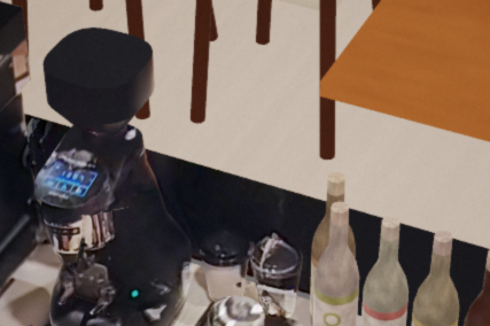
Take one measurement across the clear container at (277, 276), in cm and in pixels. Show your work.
Real size: about 13.7 cm
Endpoints: (277, 238), (277, 321)
Apparent size = 321 - 238 = 83 px
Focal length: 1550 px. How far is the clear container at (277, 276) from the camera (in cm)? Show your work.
Depth = focal length * real size / apparent size = 1550 * 13.7 / 83 = 255.8 cm
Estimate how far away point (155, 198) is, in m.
2.31
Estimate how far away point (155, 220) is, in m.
2.33
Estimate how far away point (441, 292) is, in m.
2.23
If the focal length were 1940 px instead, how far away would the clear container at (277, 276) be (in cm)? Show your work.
Depth = focal length * real size / apparent size = 1940 * 13.7 / 83 = 320.2 cm
